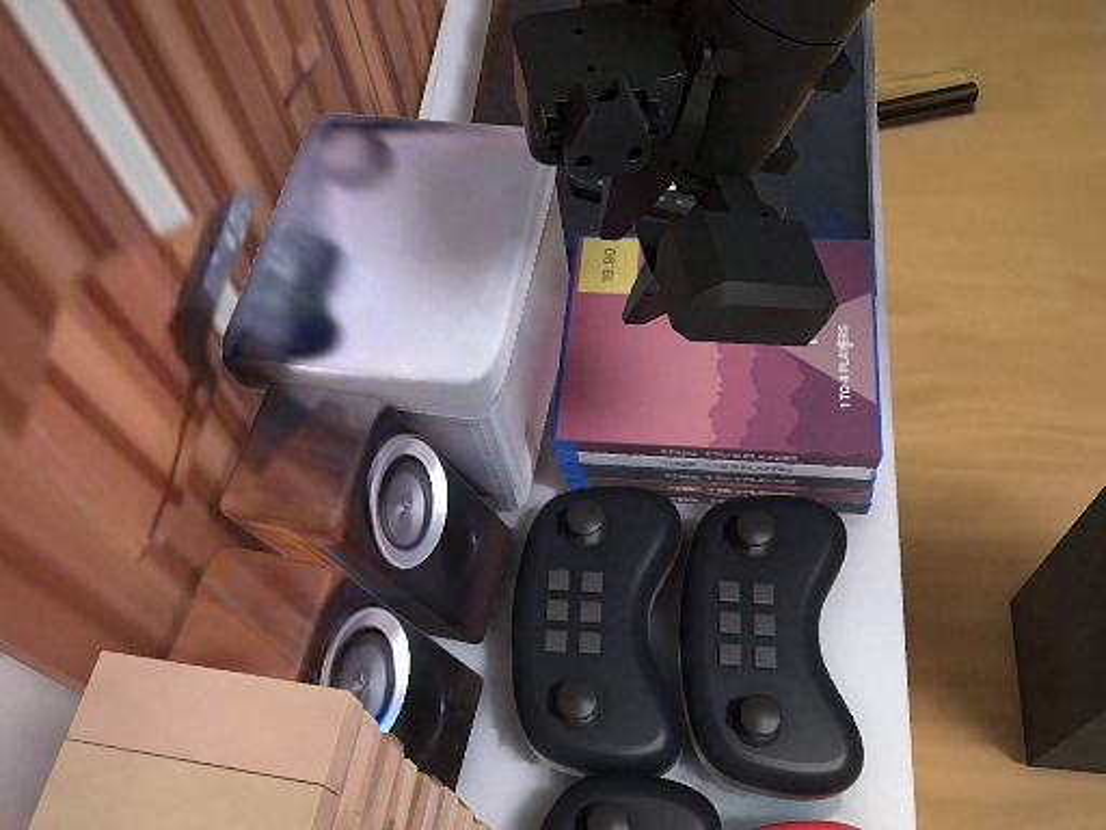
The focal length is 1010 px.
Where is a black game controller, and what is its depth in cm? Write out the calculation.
Location: (754, 684)
Opposite edges: (754, 495), (778, 799)
Span in the image = sqrt((778 - 754)^2 + (799 - 495)^2) = 305 px
Actual span ≈ 15.0 cm
Distance = focal length * actual span / span in the image = 1010 * 15.0 / 305 = 49.7 cm
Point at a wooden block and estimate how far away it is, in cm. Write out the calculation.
Location: (273, 725)
Opposite edges: (84, 689), (352, 744)
Span in the image = sqrt((352 - 84)^2 + (744 - 689)^2) = 274 px
Actual span ≈ 7.7 cm
Distance = focal length * actual span / span in the image = 1010 * 7.7 / 274 = 28.4 cm
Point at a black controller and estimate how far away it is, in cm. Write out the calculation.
Location: (601, 571)
Opposite edges: (510, 633), (647, 631)
Span in the image = sqrt((647 - 510)^2 + (633 - 631)^2) = 137 px
Actual span ≈ 7.0 cm
Distance = focal length * actual span / span in the image = 1010 * 7.0 / 137 = 51.6 cm
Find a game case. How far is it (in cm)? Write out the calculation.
Location: (713, 465)
Opposite edges: (553, 456), (874, 473)
Span in the image = sqrt((874 - 553)^2 + (473 - 456)^2) = 321 px
Actual span ≈ 16.7 cm
Distance = focal length * actual span / span in the image = 1010 * 16.7 / 321 = 52.5 cm
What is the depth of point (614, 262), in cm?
57.5
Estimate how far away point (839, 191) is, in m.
0.617
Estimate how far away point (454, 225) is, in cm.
49.2
